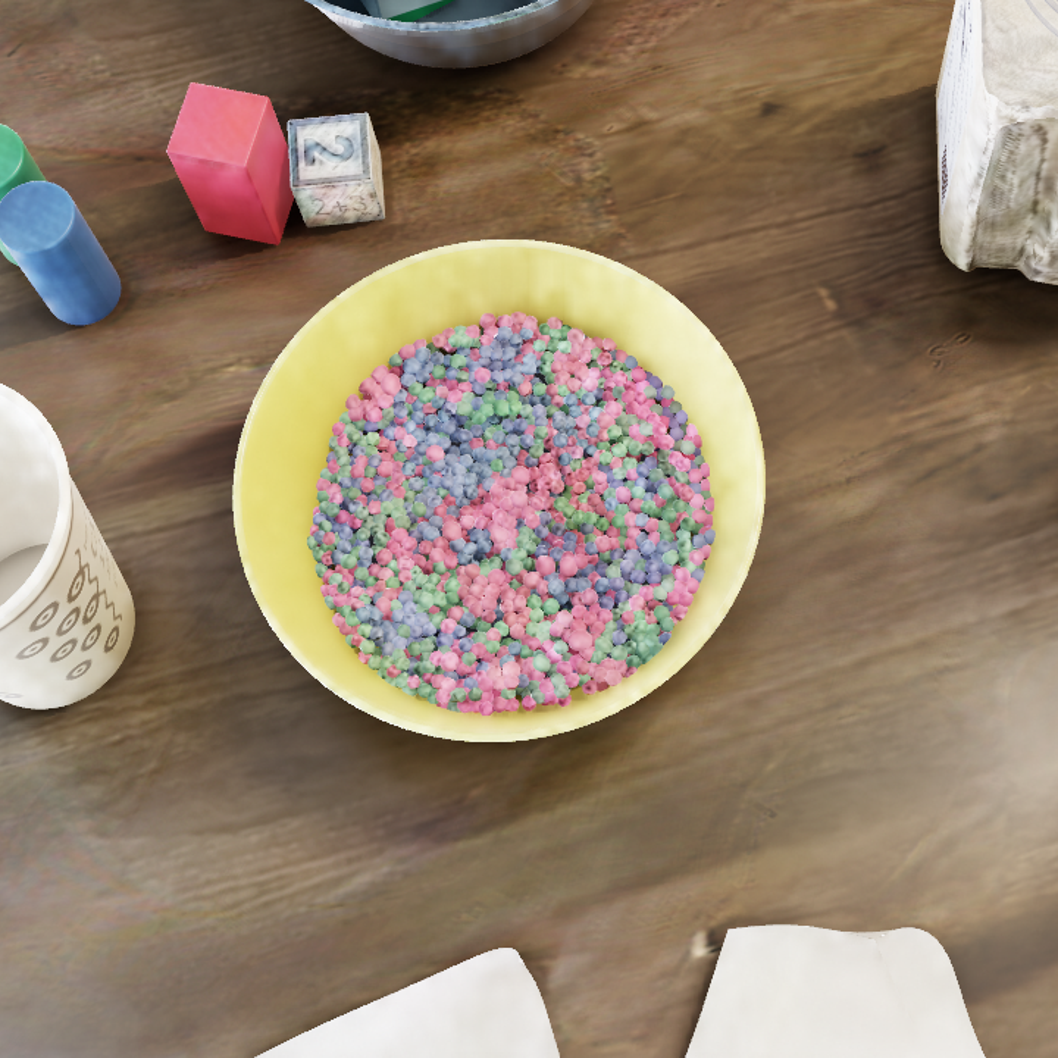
Give me the width of the blue cylinder block near x=66, y=250, please.
1) 1 in
2) 2 in
1
Determine the physical width of the yellow bowl near x=366, y=324.
1) 7 in
2) 3 in
3) 4 in
1
Measure the blue cylinder block near x=66, y=250 to the small multicoloured balls near x=601, y=437, straight line.
1) 22 in
2) 13 in
3) 36 in
4) 8 in
4
For this image, determine the depth of the small multicoloured balls near x=601, y=437.
1) 43 in
2) 16 in
3) 26 in
3
the depth at the yellow bowl near x=366, y=324?
1) 13 in
2) 26 in
2
dist the yellow bowl near x=366, y=324 to the number block near x=341, y=149?
1) 7 in
2) 13 in
3) 3 in
4) 24 in
3
